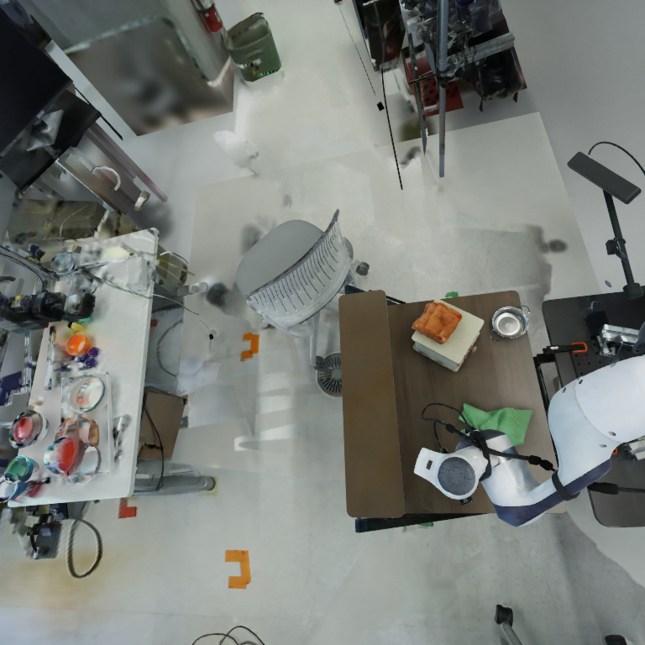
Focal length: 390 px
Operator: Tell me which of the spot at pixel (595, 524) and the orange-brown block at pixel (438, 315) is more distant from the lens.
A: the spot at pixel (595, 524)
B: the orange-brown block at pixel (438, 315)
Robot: A
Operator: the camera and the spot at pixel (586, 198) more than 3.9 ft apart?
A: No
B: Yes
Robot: B
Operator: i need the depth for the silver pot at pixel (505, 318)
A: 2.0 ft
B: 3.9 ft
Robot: B
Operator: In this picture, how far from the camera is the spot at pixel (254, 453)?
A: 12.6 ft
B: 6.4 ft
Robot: B
